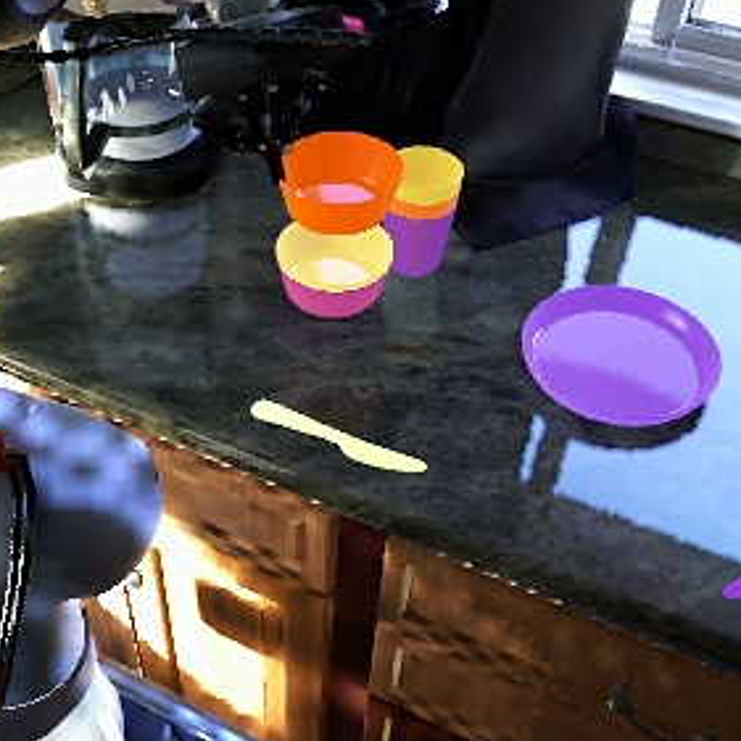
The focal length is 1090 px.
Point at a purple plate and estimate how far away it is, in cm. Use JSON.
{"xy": [634, 381], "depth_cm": 104.8}
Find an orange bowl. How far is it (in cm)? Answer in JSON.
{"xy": [344, 188], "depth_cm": 108.0}
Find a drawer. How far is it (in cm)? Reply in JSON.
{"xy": [462, 684], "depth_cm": 113.5}
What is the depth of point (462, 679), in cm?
113.5
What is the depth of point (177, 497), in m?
1.164
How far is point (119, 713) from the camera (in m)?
0.894
